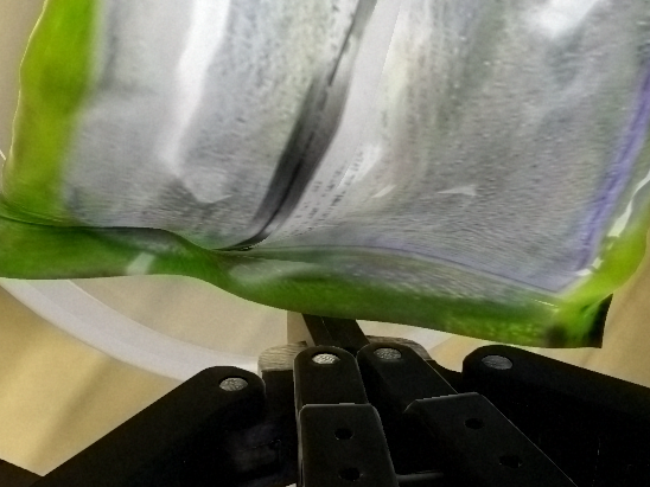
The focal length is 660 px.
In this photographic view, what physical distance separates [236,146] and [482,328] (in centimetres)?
6.7

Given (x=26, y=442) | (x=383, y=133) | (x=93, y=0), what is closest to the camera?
(x=93, y=0)

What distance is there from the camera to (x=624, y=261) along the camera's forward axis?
154 millimetres

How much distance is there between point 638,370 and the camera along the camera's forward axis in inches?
12.98

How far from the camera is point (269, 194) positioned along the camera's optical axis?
0.385ft

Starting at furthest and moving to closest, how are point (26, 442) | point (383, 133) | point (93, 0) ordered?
1. point (26, 442)
2. point (383, 133)
3. point (93, 0)

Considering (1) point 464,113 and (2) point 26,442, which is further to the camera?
(2) point 26,442

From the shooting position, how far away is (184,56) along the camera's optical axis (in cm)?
11.0

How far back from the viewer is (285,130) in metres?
0.12

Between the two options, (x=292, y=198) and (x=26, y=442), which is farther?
(x=26, y=442)

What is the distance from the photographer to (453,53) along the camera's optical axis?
0.14m

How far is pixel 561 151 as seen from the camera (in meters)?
0.14

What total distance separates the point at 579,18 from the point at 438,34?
0.03 metres

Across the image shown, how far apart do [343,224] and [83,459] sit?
63mm

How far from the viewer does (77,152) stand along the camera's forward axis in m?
0.11

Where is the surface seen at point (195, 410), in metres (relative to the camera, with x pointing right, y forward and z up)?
(-0.022, 0.107, -0.028)

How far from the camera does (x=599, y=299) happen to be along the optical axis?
16.0cm

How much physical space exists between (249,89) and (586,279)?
0.08 m

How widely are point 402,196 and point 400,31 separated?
0.102 feet

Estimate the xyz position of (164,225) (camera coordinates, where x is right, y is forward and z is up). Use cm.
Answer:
(-2.9, 11.6, 0.3)

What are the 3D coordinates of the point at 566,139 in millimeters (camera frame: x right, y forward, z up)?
(48, 144, 21)
